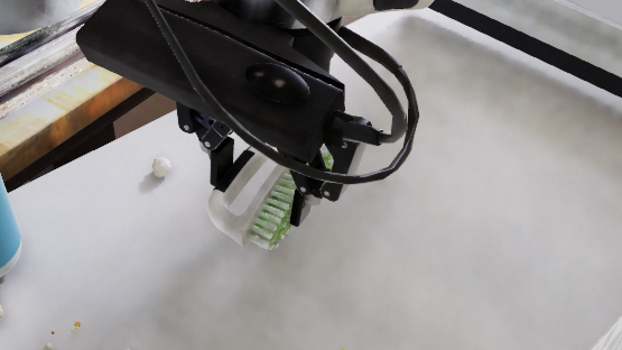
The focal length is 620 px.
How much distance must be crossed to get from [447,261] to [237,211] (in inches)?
7.07

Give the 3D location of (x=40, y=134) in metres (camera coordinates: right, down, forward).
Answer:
(-0.237, -0.036, 0.560)

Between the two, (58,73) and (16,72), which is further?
(58,73)

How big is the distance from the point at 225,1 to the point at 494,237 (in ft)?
1.049

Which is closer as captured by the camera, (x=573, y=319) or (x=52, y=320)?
(x=52, y=320)

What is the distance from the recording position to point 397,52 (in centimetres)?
71.3

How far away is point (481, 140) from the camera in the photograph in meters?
0.618

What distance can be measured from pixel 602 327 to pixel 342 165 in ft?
0.838

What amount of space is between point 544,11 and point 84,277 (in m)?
0.540

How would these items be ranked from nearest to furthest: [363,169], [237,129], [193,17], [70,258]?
[237,129] → [193,17] → [70,258] → [363,169]

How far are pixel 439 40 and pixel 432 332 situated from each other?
1.324ft

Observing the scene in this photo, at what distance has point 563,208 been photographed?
0.563 m

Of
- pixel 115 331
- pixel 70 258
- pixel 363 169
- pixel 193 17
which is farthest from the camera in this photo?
pixel 363 169

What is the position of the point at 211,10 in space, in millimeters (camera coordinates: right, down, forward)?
(-52, -86, 328)

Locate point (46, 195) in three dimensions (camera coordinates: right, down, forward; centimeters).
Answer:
(-21.2, 1.7, 51.0)

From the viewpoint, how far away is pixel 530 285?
49.7cm

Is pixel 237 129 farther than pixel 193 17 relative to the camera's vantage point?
No

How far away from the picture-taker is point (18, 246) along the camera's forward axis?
1.477 ft

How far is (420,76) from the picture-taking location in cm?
68.4

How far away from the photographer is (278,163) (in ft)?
0.908

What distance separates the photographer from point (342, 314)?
0.460 metres

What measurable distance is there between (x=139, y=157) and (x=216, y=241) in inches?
4.55

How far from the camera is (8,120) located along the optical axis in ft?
1.843
